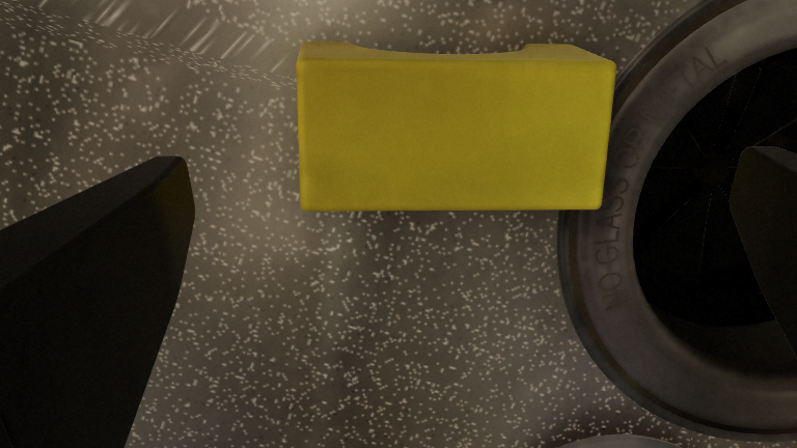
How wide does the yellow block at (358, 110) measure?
That'd be about 3.0 centimeters.
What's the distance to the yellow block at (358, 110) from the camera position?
Looks like 13.6 centimeters.
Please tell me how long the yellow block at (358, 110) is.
It measures roughly 5.9 centimeters.
